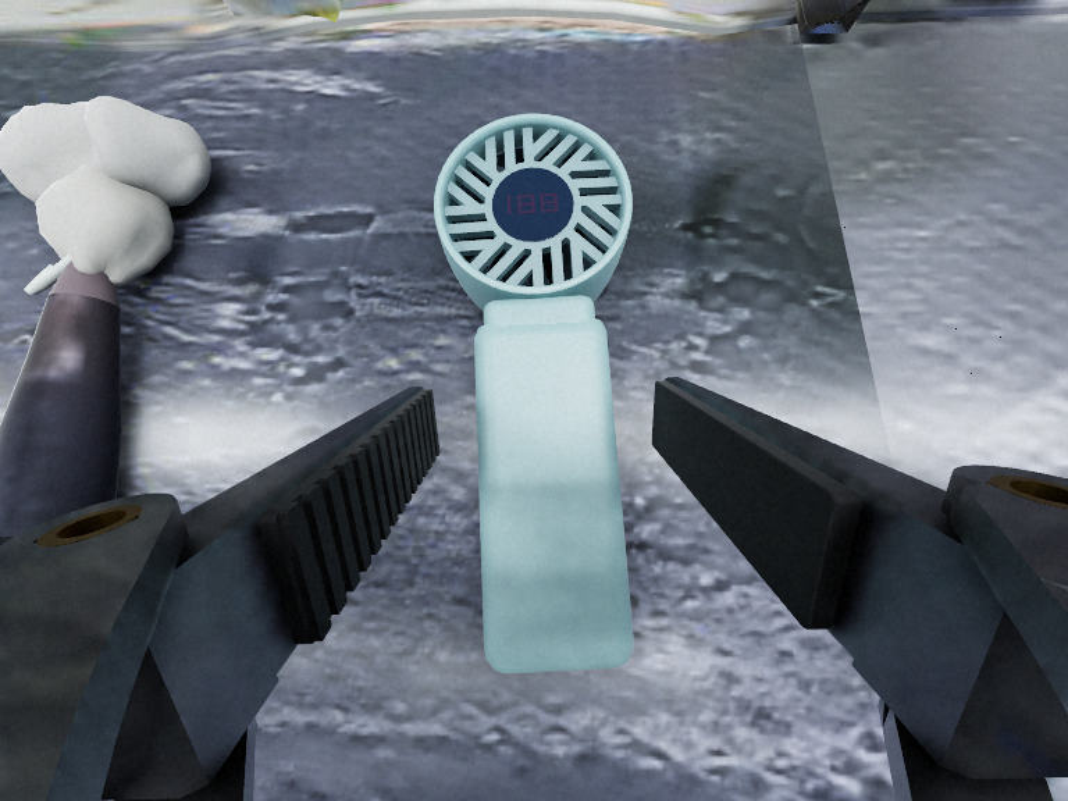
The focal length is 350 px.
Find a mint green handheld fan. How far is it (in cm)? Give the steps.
Pixel: (540, 440)
Edges: (533, 114), (534, 673)
Apparent size = sqrt((534 - 533)^2 + (673 - 114)^2) = 559 px
True size ≈ 17.8 cm
Distance from the camera = focal length * true size / apparent size = 350 * 17.8 / 559 = 11.1 cm
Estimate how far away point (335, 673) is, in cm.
11.6
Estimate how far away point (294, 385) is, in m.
0.137
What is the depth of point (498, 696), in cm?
11.4
